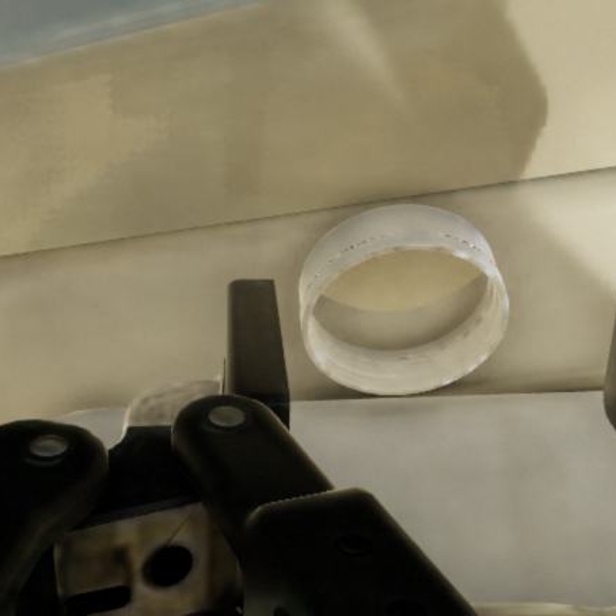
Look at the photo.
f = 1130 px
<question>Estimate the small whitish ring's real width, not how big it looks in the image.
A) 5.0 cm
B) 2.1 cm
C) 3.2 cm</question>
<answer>C</answer>
